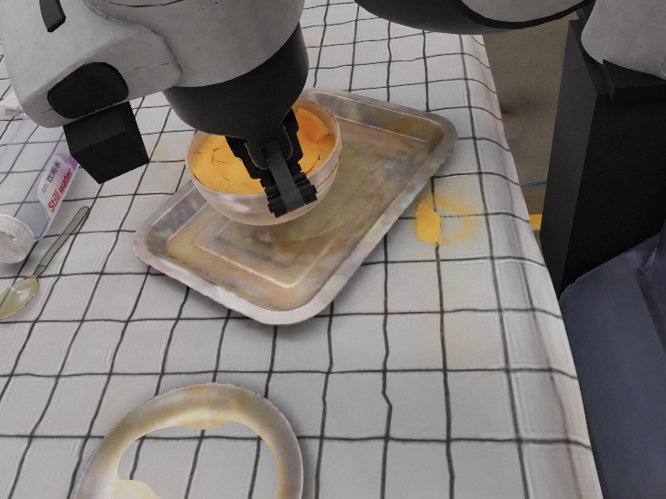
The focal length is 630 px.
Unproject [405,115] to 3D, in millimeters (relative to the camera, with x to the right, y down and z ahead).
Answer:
(65, -121, 568)

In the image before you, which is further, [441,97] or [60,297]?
[441,97]

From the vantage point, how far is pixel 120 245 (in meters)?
0.526

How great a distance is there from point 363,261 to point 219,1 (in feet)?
0.846

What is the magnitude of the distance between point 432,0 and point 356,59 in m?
0.549

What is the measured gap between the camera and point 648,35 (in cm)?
54.9

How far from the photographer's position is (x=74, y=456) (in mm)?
395

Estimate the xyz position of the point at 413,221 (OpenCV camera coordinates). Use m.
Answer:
(0.064, -0.023, 0.500)

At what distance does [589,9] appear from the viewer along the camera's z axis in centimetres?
65.4

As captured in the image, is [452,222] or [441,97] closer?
[452,222]

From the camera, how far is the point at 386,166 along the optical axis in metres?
0.544

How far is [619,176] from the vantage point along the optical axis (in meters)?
0.647

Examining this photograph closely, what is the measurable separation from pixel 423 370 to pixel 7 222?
348 millimetres

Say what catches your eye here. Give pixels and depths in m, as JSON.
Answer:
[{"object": "translucent spoon", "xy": [2, 310], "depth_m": 0.488}]

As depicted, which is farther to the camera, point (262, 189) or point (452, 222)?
point (452, 222)

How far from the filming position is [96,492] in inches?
14.74

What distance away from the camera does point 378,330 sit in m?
0.430

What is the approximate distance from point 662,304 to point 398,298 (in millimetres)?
284
